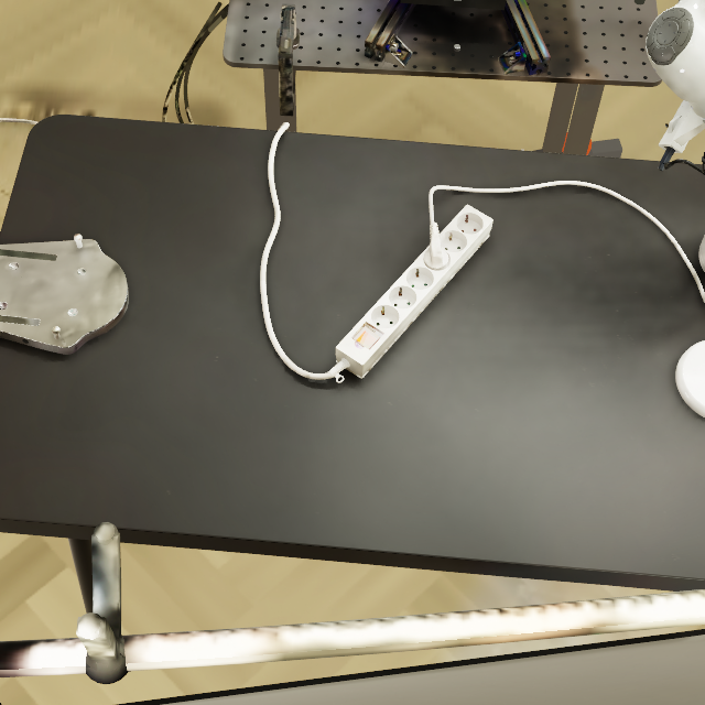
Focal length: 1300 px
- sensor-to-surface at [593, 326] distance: 1.9 metres
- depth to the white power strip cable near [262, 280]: 1.9 metres
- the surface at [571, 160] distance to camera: 2.0 metres
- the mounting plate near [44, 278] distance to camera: 1.9 metres
